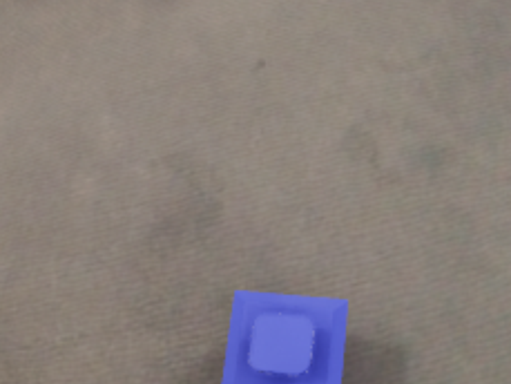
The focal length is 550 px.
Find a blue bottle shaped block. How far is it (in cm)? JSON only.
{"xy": [275, 333], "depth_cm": 18.9}
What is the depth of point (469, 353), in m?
0.261
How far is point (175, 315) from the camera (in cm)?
28.9
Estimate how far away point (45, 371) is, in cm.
28.3
